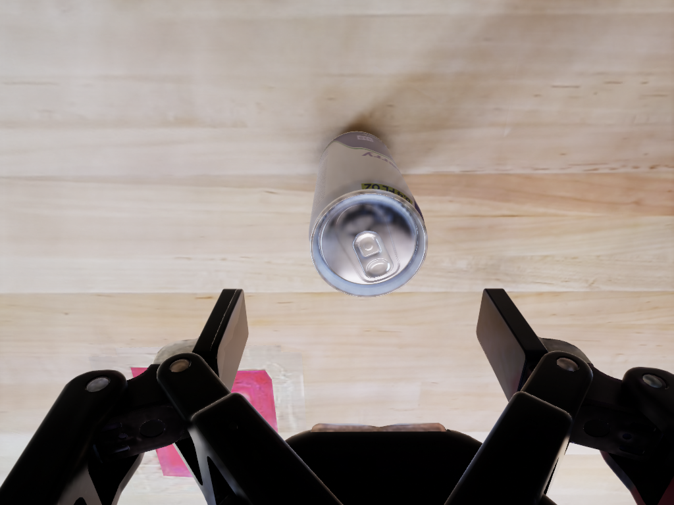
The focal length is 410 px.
The can at (381, 258) — depth?
a: 7 inches
b: 11 inches

a

The spot at pixel (41, 429) and the spot at pixel (443, 116): which is further from the camera?
a: the spot at pixel (41, 429)
b: the spot at pixel (443, 116)

b

Distance of the spot at pixel (592, 233) from the lens?
a: 19 inches
b: 8 inches
c: 13 inches

c

Determine whether the spot at pixel (566, 311) is positioned at a distance of less than 20 inches from the camera.
a: Yes
b: No

a

Depth estimate for the spot at pixel (420, 198), please.
a: 12 inches
b: 34 inches
c: 20 inches

a

Find the distance between the spot at pixel (566, 311) and the can at (381, 258).
a: 18 inches
b: 10 inches

b

